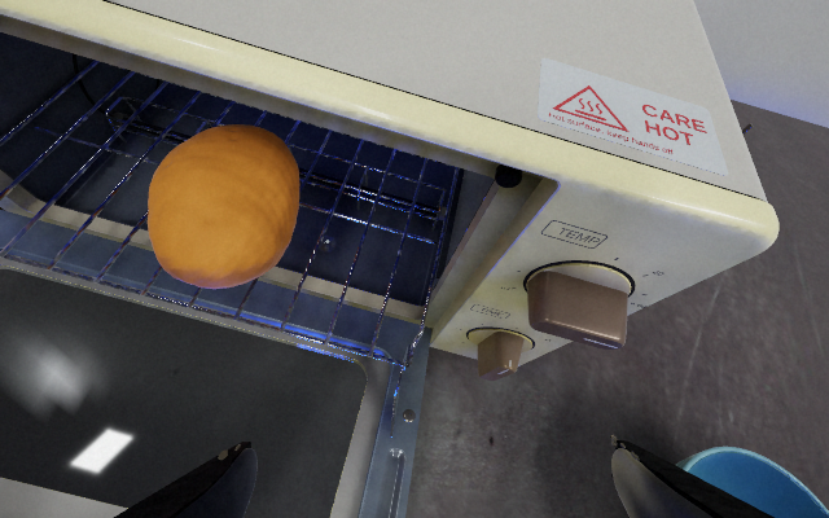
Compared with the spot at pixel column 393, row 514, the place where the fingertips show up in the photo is higher.
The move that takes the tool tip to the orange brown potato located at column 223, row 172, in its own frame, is 9 centimeters to the left, 8 centimeters up and 7 centimeters forward.
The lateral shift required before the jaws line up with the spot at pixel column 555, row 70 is 4 centimeters to the right.
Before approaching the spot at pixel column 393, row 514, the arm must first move 1 centimeter to the left and 7 centimeters down.
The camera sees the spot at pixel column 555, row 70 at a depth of 11 centimeters.
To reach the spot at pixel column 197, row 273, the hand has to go left.
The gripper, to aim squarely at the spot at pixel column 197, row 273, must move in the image up.
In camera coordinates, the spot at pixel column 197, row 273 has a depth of 14 centimeters.
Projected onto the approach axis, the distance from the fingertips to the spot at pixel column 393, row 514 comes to 5 centimeters.
